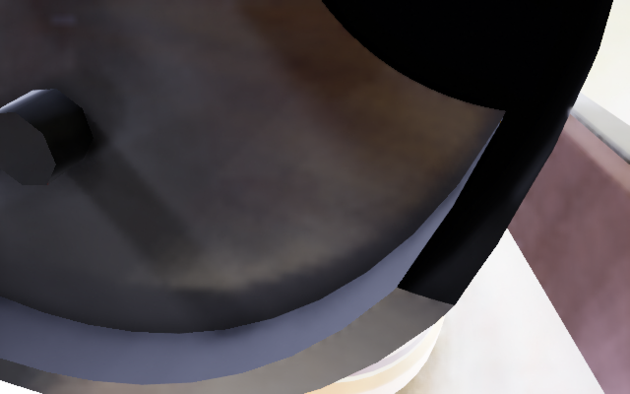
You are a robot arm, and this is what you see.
foreground pick, pixel (604, 331) vs pixel (156, 120):
pixel (156, 120)
camera range to pixel (565, 321):
0.070 m
dist pixel (565, 156) to pixel (362, 238):
0.055 m
distance from camera to pixel (500, 334):
0.108 m
estimated depth of pixel (565, 156):
0.070 m
camera depth of pixel (362, 238):
0.021 m
